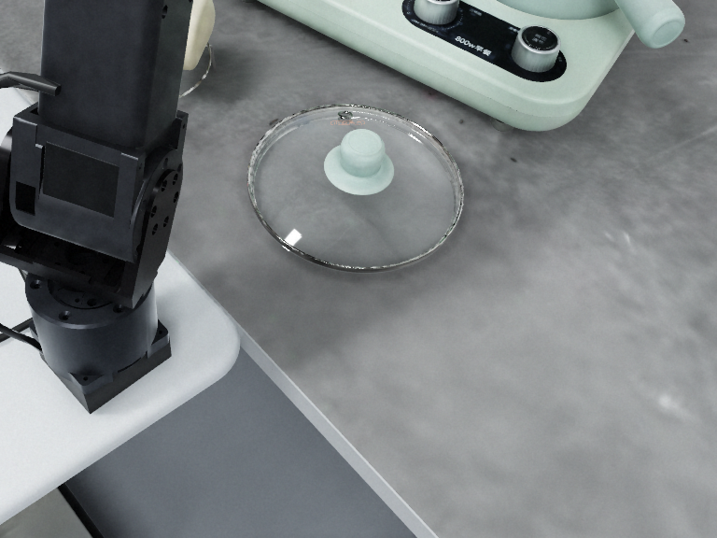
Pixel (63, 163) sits fifteen inches from the camera.
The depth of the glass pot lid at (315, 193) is twenty-three inches.
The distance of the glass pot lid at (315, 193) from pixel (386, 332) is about four inches.
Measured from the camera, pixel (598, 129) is twenty-seven inches away.
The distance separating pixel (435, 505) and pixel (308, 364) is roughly five inches.
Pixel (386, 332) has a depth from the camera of twenty-two inches.
